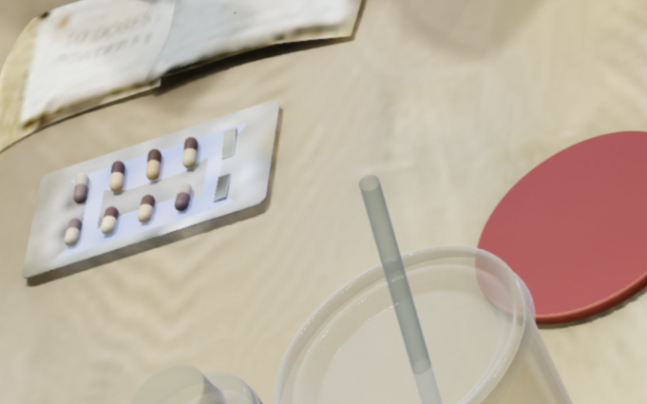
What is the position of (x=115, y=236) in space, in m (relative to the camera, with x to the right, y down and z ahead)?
(-0.080, 0.013, 1.882)

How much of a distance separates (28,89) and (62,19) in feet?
0.13

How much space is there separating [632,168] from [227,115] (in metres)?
0.21

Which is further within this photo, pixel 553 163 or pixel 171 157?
pixel 171 157

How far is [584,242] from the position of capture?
1740 mm

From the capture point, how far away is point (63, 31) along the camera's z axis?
1.99 metres

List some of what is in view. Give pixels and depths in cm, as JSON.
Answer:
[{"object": "red coaster", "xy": [573, 203], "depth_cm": 175.8}, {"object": "drinking straw", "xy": [406, 319], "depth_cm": 155.9}]

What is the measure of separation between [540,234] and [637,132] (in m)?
0.05

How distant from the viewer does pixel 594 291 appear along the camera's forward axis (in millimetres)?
1720

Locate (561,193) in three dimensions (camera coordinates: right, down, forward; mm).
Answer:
(86, -3, 1766)

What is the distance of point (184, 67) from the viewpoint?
6.336 feet

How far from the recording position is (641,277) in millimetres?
1713

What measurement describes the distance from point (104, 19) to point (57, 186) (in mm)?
90

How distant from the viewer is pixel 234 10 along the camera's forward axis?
76.39 inches

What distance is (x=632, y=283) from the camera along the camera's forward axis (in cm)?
171.3

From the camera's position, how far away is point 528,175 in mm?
1782

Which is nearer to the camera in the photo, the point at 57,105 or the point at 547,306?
the point at 547,306
